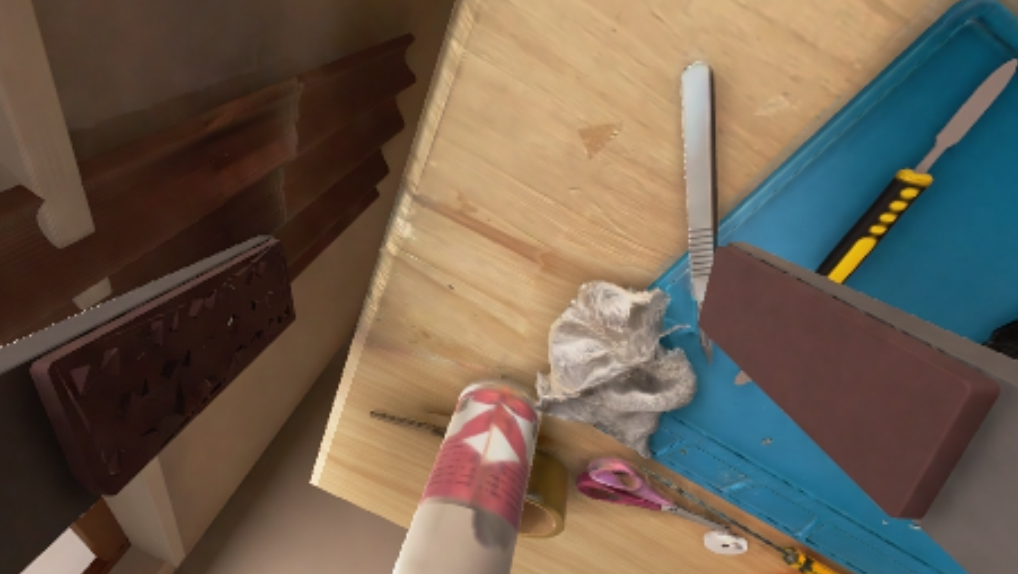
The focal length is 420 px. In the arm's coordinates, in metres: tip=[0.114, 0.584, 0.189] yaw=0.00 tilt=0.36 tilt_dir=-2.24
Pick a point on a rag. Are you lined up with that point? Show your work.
Rag: at (603, 337)
Where the gripper would land: (557, 132)
Offset right in the image: about 0.036 m
Offset up in the image: about -0.088 m
Image right, in the arm's axes = (cos(yaw), sin(yaw)) = (cos(0.00), sin(0.00)) = (1.000, 0.000)
Image up, in the arm's axes = (-sin(yaw), cos(yaw)) = (0.000, 1.000)
Move = offset right * image right + offset up * image up = 0.036 * (1.000, 0.000) + (-0.088) * (0.000, 1.000) = (0.036, -0.088) m
Goal = tip + move = (0.114, 0.584) + (0.036, -0.088) = (0.150, 0.496) m
Distance to move = sqrt(0.036^2 + (-0.088)^2) = 0.095 m
Lined up (within 0.02 m)? 0.095 >= 0.02, so no
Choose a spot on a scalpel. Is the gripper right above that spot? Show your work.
Scalpel: at (698, 220)
Where the gripper would land: (557, 132)
Offset right in the image: about 0.063 m
Offset up in the image: about -0.029 m
Image right, in the arm's axes = (cos(yaw), sin(yaw)) = (cos(0.00), sin(0.00)) = (1.000, 0.000)
Image up, in the arm's axes = (-sin(yaw), cos(yaw)) = (0.000, 1.000)
Move = offset right * image right + offset up * image up = 0.063 * (1.000, 0.000) + (-0.029) * (0.000, 1.000) = (0.063, -0.029) m
Goal = tip + move = (0.114, 0.584) + (0.063, -0.029) = (0.177, 0.555) m
Distance to move = sqrt(0.063^2 + (-0.029)^2) = 0.069 m
Lined up (within 0.02 m)? 0.069 >= 0.02, so no
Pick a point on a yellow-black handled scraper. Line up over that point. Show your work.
Yellow-black handled scraper: at (901, 197)
Where the gripper would land: (557, 132)
Offset right in the image: about 0.124 m
Offset up in the image: about -0.010 m
Image right, in the arm's axes = (cos(yaw), sin(yaw)) = (cos(0.00), sin(0.00)) = (1.000, 0.000)
Image up, in the arm's axes = (-sin(yaw), cos(yaw)) = (0.000, 1.000)
Move = offset right * image right + offset up * image up = 0.124 * (1.000, 0.000) + (-0.010) * (0.000, 1.000) = (0.124, -0.010) m
Goal = tip + move = (0.114, 0.584) + (0.124, -0.010) = (0.238, 0.574) m
Distance to move = sqrt(0.124^2 + (-0.010)^2) = 0.124 m
Lined up before the move (within 0.02 m)? 0.124 >= 0.02, so no
